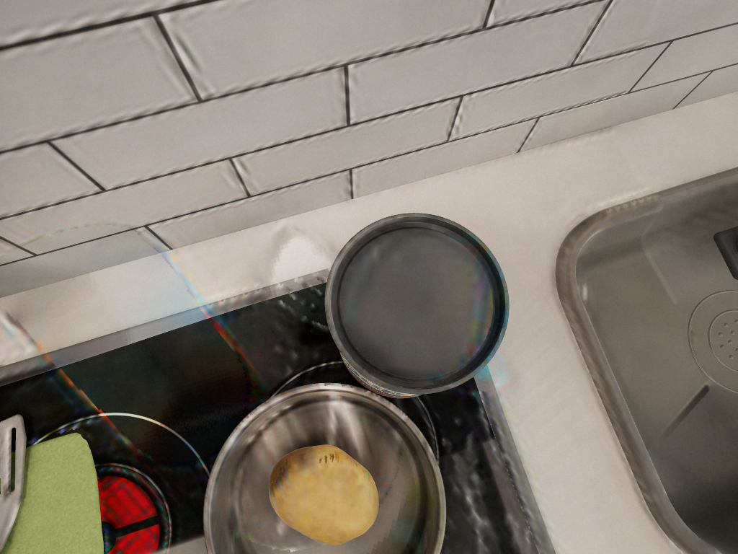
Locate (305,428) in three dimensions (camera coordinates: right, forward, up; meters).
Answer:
(-0.031, 0.237, -0.073)

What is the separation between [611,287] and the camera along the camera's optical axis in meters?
0.318

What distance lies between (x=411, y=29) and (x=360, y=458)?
0.183m

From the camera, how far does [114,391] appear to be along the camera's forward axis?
9.52 inches

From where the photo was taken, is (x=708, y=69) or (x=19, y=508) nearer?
(x=19, y=508)

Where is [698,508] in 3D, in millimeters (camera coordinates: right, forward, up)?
(187, 279, -132)

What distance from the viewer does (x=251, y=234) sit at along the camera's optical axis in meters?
0.268

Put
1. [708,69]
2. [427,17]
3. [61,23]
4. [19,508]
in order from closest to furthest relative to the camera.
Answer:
[61,23] < [427,17] < [19,508] < [708,69]

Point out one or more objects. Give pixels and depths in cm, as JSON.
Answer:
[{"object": "soup can", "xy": [413, 332], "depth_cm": 17.0}, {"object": "yellow potato", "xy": [308, 487], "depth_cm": 20.3}]

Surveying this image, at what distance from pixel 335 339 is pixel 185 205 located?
107 millimetres

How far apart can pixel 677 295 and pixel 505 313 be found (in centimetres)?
21.2

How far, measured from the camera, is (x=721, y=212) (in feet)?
1.058

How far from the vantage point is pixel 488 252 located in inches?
6.89

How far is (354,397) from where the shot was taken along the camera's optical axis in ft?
0.763

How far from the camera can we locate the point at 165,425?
238 millimetres

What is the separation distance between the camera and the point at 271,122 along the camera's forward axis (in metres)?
0.185

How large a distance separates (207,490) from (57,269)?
0.444ft

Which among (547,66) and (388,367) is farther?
(547,66)
